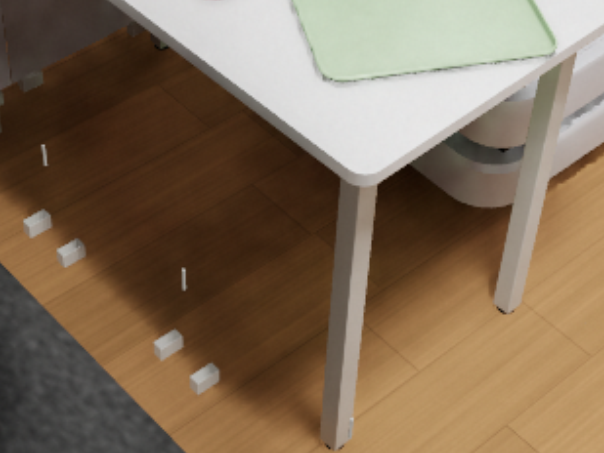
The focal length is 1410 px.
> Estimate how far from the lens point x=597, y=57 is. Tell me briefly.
It's roughly 2.73 metres from the lens.
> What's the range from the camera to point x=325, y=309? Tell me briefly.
It's roughly 2.72 metres from the lens.
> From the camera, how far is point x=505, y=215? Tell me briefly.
I'd estimate 2.91 metres.
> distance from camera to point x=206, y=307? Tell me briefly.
It's roughly 2.71 metres from the lens.
